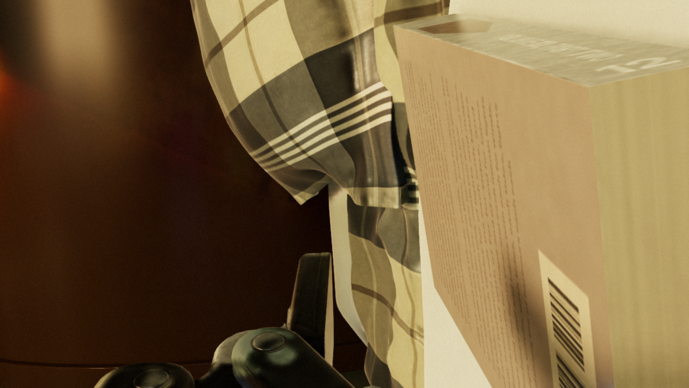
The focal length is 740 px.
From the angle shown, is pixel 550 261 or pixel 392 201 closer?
pixel 550 261

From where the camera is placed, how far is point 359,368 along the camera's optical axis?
4.606ft

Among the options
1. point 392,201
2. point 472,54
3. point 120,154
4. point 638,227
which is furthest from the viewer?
point 120,154

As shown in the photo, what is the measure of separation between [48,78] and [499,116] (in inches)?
48.35

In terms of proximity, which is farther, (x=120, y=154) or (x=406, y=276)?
(x=120, y=154)

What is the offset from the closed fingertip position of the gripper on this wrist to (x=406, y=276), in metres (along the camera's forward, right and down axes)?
(0.569, 0.028, 0.063)

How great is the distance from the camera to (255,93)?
2.802 ft

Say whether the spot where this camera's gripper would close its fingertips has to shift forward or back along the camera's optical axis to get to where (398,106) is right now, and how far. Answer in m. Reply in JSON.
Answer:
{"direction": "forward", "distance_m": 0.508}

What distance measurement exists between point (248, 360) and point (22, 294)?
54.33 inches

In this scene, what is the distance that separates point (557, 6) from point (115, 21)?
111.3 centimetres

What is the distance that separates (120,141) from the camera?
1.269 metres

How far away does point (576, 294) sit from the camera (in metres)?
0.133

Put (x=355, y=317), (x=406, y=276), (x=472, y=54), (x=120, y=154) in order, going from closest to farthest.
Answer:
(x=472, y=54) → (x=406, y=276) → (x=355, y=317) → (x=120, y=154)

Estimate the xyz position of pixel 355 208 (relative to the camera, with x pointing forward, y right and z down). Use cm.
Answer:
(90.1, 1.3, 1.8)

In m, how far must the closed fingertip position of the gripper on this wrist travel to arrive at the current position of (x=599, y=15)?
0.095

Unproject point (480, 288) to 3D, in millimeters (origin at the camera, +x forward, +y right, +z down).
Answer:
(215, 39, 27)

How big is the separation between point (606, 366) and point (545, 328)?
0.032 meters

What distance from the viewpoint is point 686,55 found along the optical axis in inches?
4.70

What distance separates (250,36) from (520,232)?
27.77 inches

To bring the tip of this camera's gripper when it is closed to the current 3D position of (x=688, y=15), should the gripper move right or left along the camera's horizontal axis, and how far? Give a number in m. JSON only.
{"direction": "right", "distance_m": 0.052}

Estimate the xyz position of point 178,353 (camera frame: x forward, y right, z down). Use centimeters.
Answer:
(135.3, -30.2, 29.0)

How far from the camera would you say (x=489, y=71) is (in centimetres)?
16.0

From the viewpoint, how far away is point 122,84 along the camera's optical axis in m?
1.248

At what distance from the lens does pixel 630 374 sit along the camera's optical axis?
0.124 m

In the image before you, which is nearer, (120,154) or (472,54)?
(472,54)

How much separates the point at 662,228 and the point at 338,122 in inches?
26.07

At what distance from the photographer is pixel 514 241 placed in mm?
167
